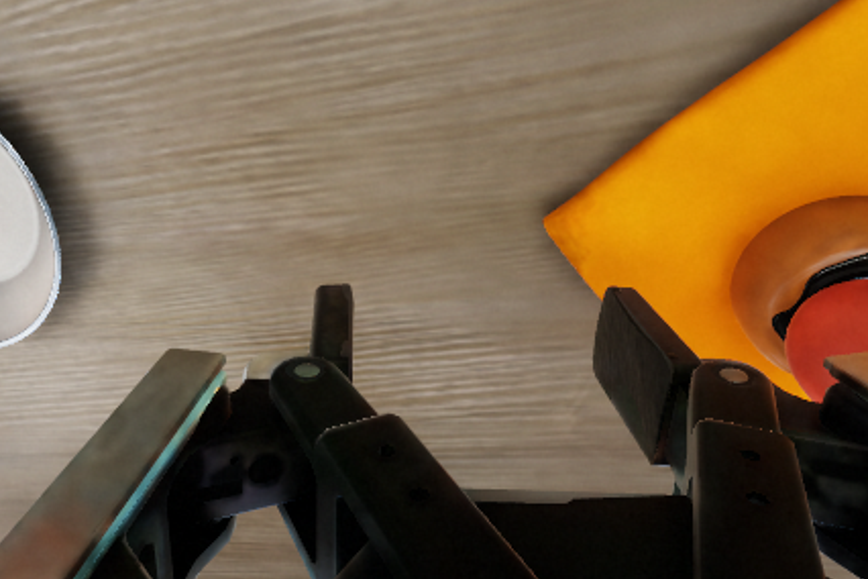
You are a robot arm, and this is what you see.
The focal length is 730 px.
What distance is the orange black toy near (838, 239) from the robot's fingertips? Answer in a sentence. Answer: The straight-line distance between the gripper tips and the orange black toy near (838, 239) is 122 mm.
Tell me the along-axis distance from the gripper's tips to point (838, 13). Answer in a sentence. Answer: The fingertips would come level with point (838, 13) after a forward move of 67 mm.
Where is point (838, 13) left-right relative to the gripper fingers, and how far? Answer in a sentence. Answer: Measured sideways from the fingers, the position of point (838, 13) is 113 mm right.
